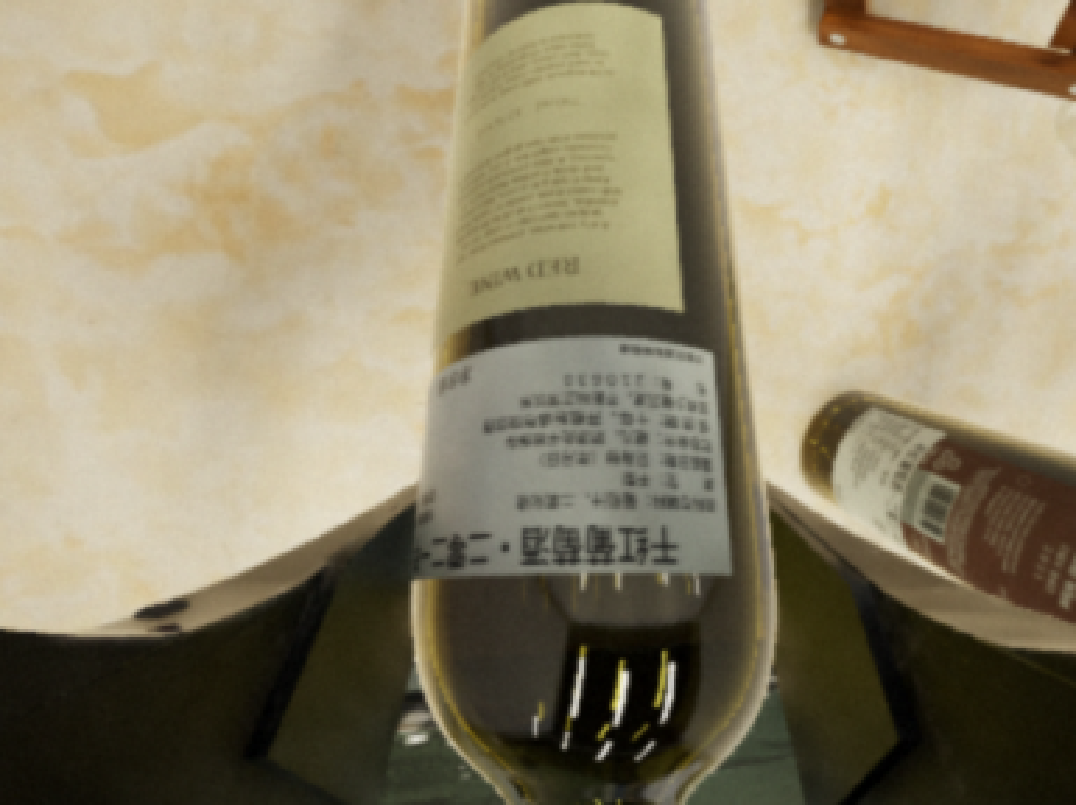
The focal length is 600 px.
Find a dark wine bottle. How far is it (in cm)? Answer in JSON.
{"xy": [627, 252], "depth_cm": 11.4}
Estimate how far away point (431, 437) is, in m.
0.118
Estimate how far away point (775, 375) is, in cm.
34.4
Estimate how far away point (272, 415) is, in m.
0.262
